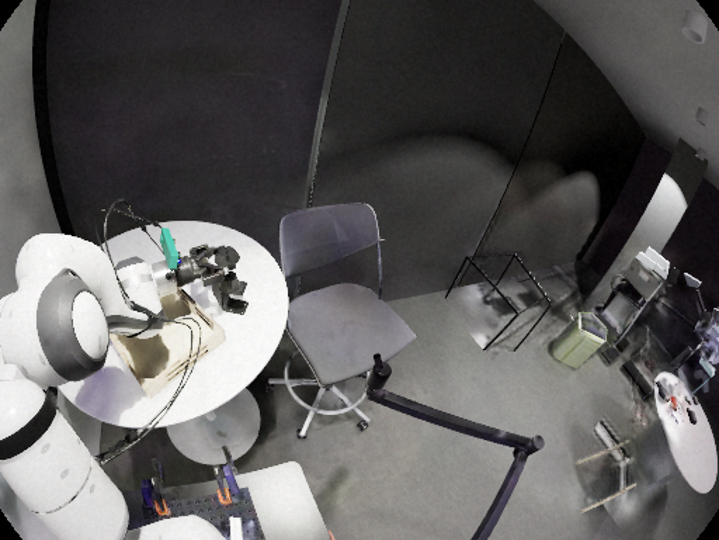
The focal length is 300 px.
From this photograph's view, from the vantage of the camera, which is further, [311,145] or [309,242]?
[311,145]

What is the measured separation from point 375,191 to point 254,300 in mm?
1143

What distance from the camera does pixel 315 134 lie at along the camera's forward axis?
1.39m

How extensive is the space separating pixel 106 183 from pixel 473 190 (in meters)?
2.46

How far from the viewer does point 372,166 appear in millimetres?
1666

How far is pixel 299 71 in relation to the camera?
115.5 centimetres

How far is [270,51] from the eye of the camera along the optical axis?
104.7 cm

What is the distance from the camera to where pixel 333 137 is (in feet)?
4.75

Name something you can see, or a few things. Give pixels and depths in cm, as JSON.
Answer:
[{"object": "black angular support", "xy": [235, 304], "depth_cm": 87.3}, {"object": "chair", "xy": [322, 333], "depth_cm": 121.6}]

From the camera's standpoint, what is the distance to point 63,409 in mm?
820

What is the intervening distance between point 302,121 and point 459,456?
2.19m

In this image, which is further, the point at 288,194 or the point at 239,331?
the point at 288,194

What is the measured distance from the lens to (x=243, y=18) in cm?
90.1

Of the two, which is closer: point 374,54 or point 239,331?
point 239,331

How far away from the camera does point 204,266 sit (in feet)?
2.29

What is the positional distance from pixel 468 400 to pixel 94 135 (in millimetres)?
2868

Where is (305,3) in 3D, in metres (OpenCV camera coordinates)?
(-0.240, -1.184, 0.933)

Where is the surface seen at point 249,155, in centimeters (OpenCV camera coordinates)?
(-55.7, -57.8, 135.6)
